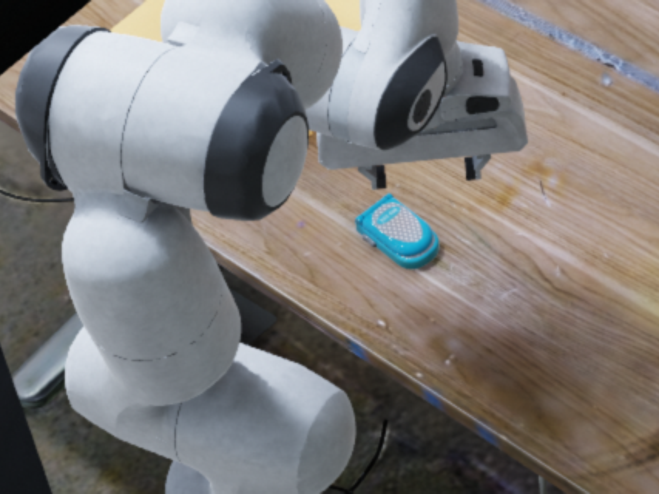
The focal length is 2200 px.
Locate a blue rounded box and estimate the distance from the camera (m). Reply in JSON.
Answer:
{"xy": [375, 227], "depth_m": 2.328}

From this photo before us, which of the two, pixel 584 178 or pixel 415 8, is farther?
pixel 584 178

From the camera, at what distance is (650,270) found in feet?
7.522

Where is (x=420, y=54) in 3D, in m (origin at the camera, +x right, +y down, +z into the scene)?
(0.079, -0.167, 1.910)

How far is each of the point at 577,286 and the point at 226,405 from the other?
0.636 m

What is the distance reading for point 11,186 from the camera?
11.860ft

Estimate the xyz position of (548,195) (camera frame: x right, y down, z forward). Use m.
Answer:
(0.236, -0.056, 2.369)

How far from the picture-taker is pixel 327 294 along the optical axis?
7.587ft

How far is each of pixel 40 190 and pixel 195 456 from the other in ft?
6.151

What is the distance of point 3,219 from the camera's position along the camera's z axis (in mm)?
3570

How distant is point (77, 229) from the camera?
1573mm

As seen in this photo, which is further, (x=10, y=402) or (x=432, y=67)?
(x=10, y=402)

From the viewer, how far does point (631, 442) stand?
2162mm

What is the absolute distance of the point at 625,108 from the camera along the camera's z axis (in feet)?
7.996

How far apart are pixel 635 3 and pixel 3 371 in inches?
32.86

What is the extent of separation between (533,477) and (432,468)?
14.6 centimetres

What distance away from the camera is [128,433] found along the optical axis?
1.803 m

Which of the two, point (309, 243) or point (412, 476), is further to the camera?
point (412, 476)
